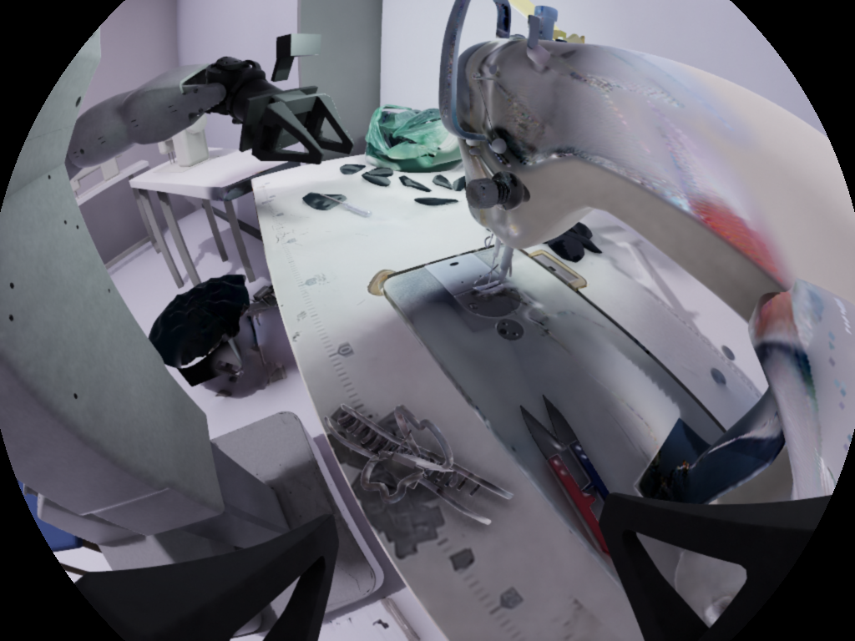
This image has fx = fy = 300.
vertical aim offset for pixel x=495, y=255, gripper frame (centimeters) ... up 11.4
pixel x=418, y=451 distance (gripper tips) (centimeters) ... 7.4
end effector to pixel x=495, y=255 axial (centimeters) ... 18.0
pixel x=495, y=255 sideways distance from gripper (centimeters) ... right 4.3
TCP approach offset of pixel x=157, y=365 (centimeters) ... 17.9
